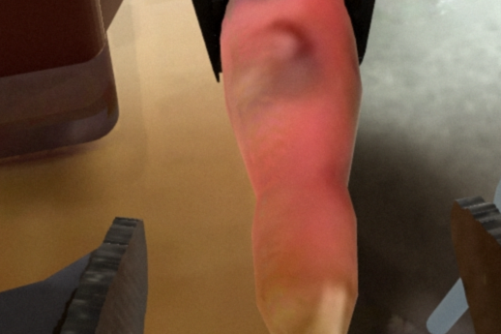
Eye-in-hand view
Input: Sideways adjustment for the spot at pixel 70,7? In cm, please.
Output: Left: 6.1 cm.
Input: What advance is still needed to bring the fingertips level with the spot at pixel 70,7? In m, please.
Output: 0.172 m.
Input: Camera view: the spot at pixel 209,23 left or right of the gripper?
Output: Left.
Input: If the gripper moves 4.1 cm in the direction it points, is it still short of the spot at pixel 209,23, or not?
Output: No.
